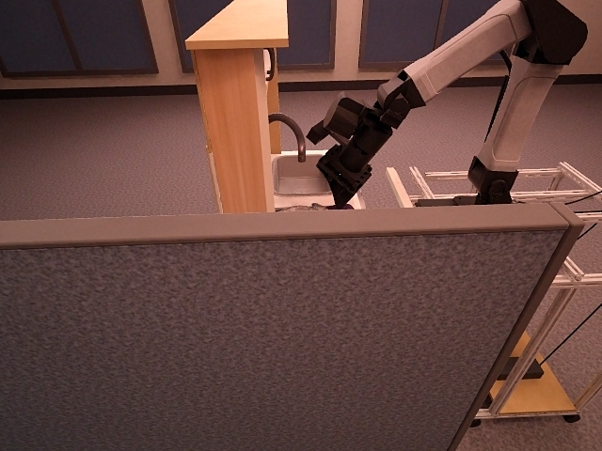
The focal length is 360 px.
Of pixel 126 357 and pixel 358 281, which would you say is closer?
pixel 358 281

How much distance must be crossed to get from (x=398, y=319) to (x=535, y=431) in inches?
37.78

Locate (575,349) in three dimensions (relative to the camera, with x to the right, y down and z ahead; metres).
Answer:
(0.987, 0.445, 1.287)

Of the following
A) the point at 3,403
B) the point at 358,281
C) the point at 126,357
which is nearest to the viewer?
the point at 358,281

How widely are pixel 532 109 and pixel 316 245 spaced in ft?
1.671

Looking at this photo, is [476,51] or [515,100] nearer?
[476,51]

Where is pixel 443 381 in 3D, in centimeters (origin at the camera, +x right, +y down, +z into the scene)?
(22.7, 24.9, 56.9)

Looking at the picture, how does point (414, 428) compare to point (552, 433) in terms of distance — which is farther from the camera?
point (552, 433)

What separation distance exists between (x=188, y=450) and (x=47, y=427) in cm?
24.5

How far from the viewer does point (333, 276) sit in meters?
0.419

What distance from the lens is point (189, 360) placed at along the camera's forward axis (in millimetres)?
509

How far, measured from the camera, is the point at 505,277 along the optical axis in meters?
0.431

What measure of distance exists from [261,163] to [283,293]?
18.0 centimetres

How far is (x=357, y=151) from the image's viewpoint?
0.683 meters

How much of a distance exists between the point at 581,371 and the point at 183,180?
2.182 meters

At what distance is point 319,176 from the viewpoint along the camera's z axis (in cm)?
115.1

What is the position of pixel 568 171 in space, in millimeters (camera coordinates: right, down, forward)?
(771, -156, 1031)

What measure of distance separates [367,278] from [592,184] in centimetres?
91.2

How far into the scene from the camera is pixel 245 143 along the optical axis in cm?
47.6

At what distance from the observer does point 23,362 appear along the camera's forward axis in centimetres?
49.7

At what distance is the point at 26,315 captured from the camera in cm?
44.0

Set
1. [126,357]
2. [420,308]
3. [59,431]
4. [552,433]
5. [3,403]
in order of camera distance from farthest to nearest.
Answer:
1. [552,433]
2. [59,431]
3. [3,403]
4. [126,357]
5. [420,308]

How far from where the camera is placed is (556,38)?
541 millimetres
